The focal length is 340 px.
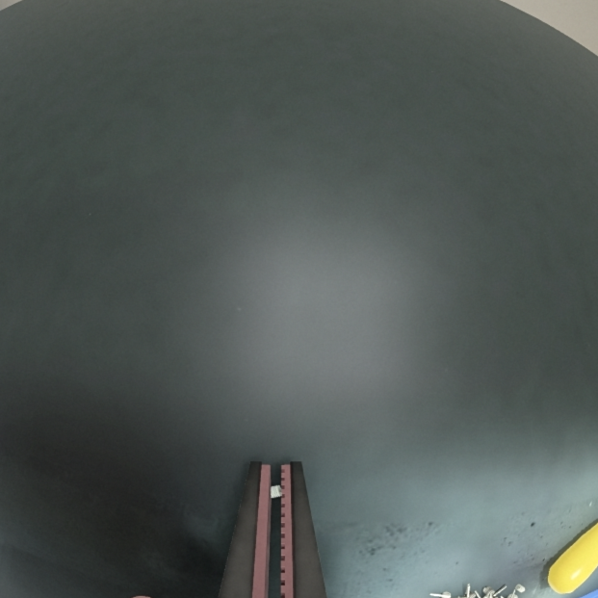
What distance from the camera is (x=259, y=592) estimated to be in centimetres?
6.0

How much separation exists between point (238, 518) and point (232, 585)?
0.077ft

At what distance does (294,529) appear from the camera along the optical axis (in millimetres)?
81

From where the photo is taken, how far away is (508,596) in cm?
11.4

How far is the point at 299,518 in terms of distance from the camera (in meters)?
0.09

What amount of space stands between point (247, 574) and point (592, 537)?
210 mm

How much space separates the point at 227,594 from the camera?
0.191 feet

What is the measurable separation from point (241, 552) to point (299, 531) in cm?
1.8

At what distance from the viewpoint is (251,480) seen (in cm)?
10.1

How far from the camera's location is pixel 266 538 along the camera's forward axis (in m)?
0.08

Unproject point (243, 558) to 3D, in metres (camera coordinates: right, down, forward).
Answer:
(-0.014, 0.068, 0.070)

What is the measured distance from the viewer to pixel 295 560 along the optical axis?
70 mm

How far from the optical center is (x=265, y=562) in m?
0.07

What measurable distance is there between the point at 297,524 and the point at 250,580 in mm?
23

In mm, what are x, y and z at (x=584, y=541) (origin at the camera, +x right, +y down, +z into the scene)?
(176, 140, 112)

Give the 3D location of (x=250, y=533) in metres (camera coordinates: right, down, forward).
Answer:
(-0.013, 0.066, 0.078)
